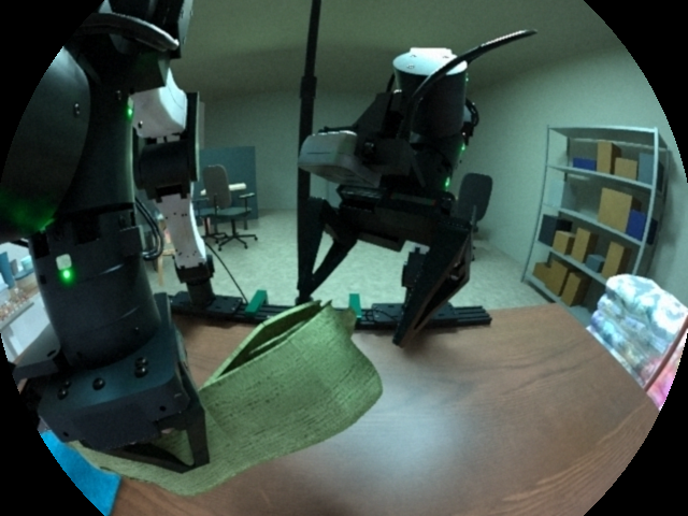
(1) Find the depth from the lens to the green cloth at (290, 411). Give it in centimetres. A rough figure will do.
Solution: 12
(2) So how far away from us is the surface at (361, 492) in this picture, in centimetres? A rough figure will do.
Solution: 19
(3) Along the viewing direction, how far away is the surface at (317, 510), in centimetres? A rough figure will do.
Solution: 17
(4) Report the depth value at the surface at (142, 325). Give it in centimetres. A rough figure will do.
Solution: 7
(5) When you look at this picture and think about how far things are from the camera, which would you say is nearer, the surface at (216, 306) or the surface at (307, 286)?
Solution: surface at (307, 286)
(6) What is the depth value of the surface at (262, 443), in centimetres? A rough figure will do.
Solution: 11
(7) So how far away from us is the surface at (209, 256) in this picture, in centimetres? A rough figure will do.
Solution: 46
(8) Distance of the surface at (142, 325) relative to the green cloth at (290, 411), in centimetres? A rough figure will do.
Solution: 10
